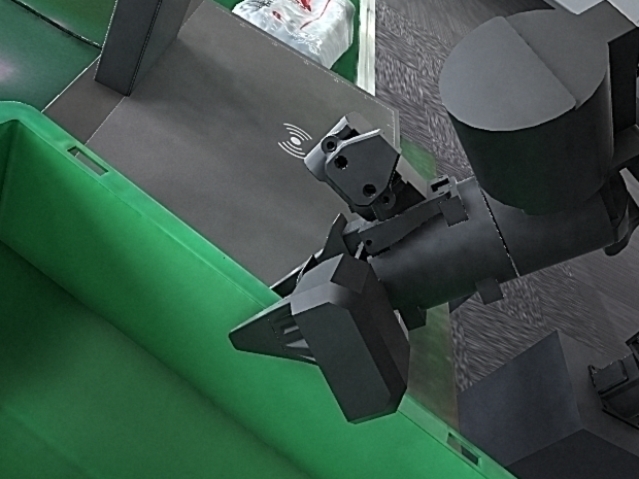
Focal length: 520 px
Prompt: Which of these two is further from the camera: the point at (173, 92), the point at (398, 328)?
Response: the point at (173, 92)

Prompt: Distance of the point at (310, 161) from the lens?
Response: 25.6 cm

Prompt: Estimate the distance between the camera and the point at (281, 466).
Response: 36.5 cm

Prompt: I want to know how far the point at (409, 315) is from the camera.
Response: 26.8 cm

